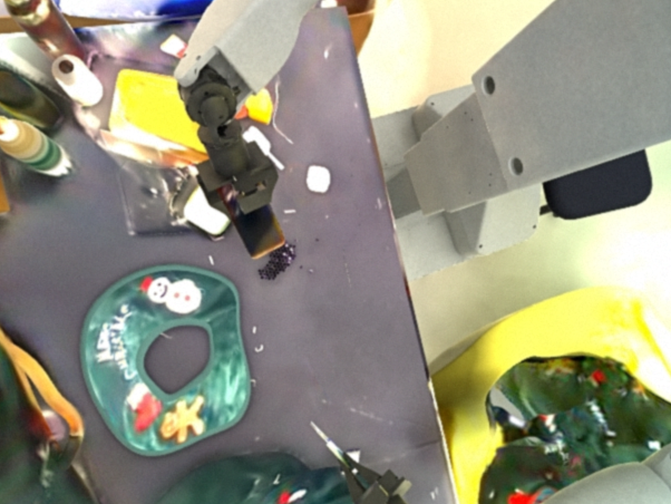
Is the clear plastic bag at (x=149, y=177) nearer the camera than the surface at (x=394, y=200) is? Answer yes or no.
Yes
Please report the distance between the lens and the surface at (x=569, y=494). [feet] Roughly is fine.
2
How far apart are the surface at (x=482, y=452) and the surface at (x=651, y=439) in real space, point to point in feet? Roughly is fine.
2
Find the real distance, not the image one, between the clear plastic bag at (x=149, y=177) and the surface at (x=654, y=480). [feet] Roughly is fine.
3
How far is the surface at (x=407, y=251) from the surface at (x=490, y=451) in feet? Roughly is fine.
2
Could you estimate how far the surface at (x=482, y=452) is from the camera in feet? Roughly is fine.
4
Is the surface at (x=407, y=251) at less than 3.1 ft from the camera? Answer yes or no.
No
